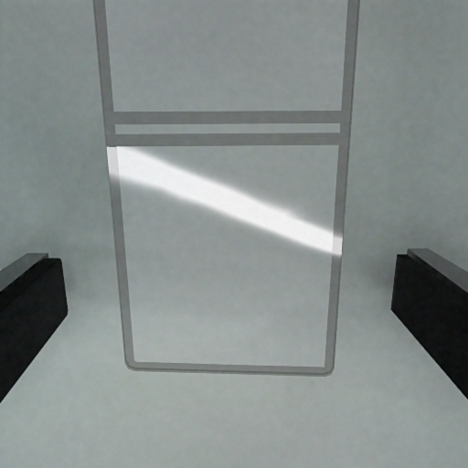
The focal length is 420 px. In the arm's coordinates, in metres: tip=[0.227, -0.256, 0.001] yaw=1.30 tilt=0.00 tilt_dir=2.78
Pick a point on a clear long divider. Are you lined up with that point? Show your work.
Clear long divider: at (213, 116)
Going straight down, the gripper lands at: (229, 272)
Error right in the image ~ -0.003 m
Error up in the image ~ 0.032 m
Image right, in the arm's axes = (cos(yaw), sin(yaw)) = (cos(1.30), sin(1.30)) = (0.267, 0.964)
Image up, in the arm's axes = (-sin(yaw), cos(yaw)) = (-0.964, 0.267)
Move = error right * image right + error up * image up = -0.003 * (0.267, 0.964) + 0.032 * (-0.964, 0.267) = (-0.032, 0.006) m
Target = tip + move = (0.227, -0.256) + (-0.032, 0.006) = (0.195, -0.250) m
Length of the move = sqrt((-0.032)**2 + 0.006**2) = 0.033 m
Lined up (within 0.02 m)? 0.033 >= 0.02, so no
